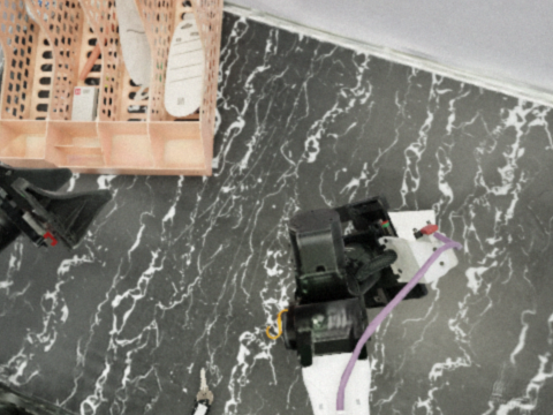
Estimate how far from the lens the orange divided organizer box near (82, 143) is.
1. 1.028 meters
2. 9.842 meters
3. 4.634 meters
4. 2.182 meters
1
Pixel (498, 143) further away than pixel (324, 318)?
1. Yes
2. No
1
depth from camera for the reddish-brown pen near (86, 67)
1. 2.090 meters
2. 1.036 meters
2
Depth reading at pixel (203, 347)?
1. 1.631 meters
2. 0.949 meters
2
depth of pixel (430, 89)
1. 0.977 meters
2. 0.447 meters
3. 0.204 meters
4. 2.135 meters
1
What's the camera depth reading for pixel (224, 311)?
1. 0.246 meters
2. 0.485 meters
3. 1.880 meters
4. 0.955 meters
4
